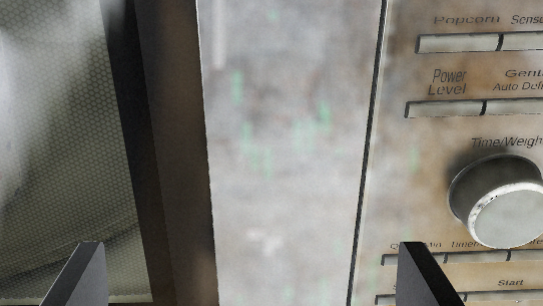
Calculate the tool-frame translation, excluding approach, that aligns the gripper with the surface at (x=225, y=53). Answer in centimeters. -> Move the gripper 0.7cm left and 5.8cm up.
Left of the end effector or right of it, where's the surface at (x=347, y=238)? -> My answer: right.
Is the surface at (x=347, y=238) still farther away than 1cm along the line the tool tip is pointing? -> Yep.
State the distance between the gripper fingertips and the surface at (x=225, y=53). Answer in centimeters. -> The gap is 5.9cm.
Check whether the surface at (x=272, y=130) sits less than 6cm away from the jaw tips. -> Yep.
